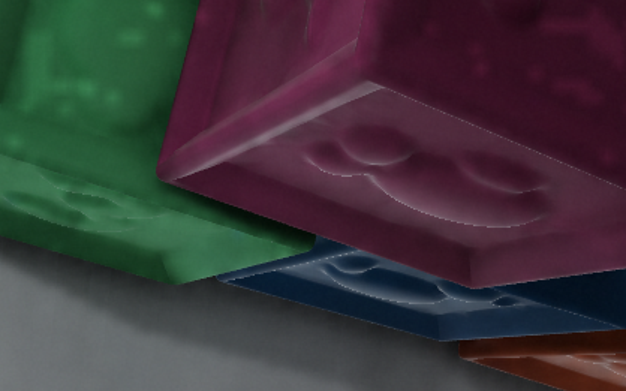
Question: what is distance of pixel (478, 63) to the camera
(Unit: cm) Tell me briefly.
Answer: The distance from the camera to pixel (478, 63) is 9.7 cm.

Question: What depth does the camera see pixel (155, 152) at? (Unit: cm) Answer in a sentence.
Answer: As far as I can tell, pixel (155, 152) is 13.8 cm from the camera.

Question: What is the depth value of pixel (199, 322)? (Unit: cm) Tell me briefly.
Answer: Pixel (199, 322) appears at a camera distance of 19.1 cm.

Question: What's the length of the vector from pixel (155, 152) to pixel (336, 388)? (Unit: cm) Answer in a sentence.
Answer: The direct distance between pixel (155, 152) and pixel (336, 388) works out to 8.2 cm.

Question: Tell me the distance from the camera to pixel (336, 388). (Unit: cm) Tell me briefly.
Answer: The distance from the camera to pixel (336, 388) is 20.2 cm.

